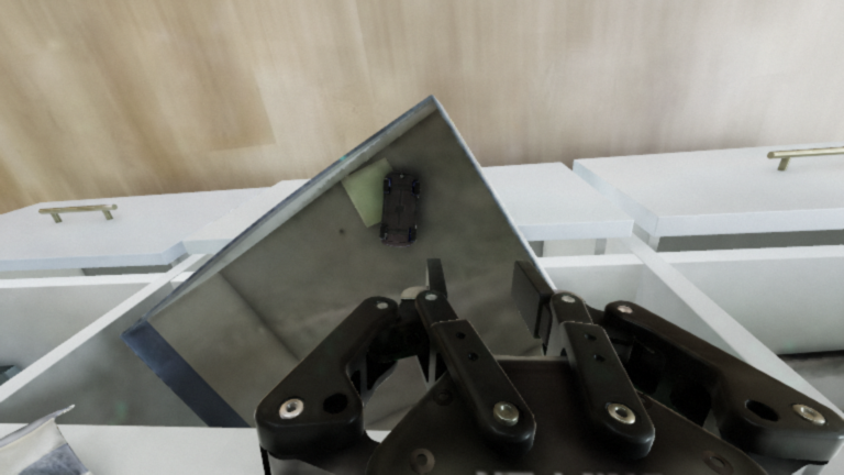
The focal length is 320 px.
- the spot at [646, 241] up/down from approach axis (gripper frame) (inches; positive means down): 2.1
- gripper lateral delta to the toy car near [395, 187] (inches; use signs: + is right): -2.0
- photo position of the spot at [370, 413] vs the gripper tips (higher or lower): lower
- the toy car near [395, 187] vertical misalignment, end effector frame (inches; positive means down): -0.8
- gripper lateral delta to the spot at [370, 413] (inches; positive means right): -3.6
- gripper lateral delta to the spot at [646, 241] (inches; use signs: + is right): 9.0
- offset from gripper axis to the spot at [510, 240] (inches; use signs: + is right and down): [2.3, 1.3]
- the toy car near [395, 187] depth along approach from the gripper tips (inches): 5.3
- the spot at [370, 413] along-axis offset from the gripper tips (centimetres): 15.8
